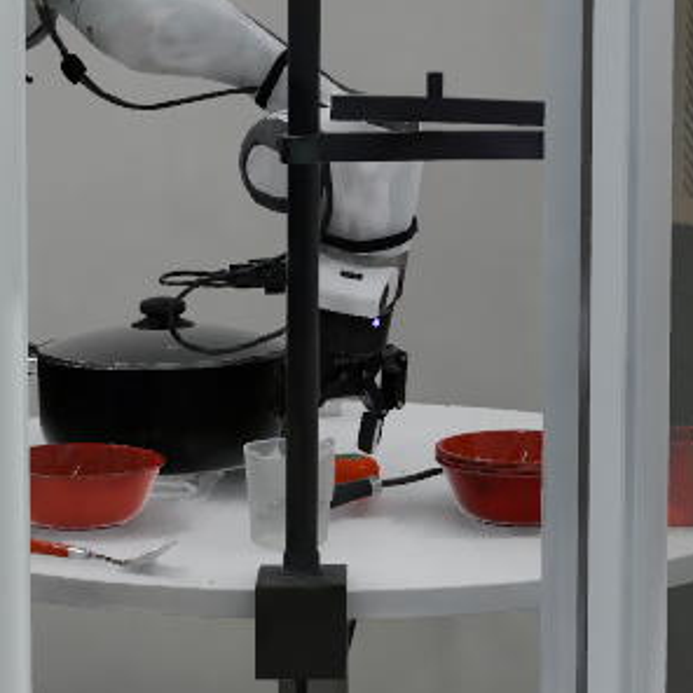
> What is the distance between the camera and the spot at (179, 183)?
I'd estimate 5.59 meters.
> Quick one: how much further out is the lowest red bowl @ (476, 499) than the spot at (19, 464)?
It's 1.43 meters deeper.
> Could you estimate how far the spot at (621, 340) is from the camera?
3.34 meters or so.
> depth check: the spot at (572, 509) vs the spot at (455, 670), which is farther
The spot at (455, 670) sits farther back.
> Give an estimate of the distance between the lowest red bowl @ (476, 499) and the spot at (389, 298).
I'd say 0.20 meters.
> The spot at (307, 263) and the spot at (455, 670): distance?
I'd say 1.89 meters.
> Give me the depth of the spot at (389, 298).
Looks like 4.01 meters.
> Depth reading at the spot at (307, 263)?
Maybe 3.69 meters.
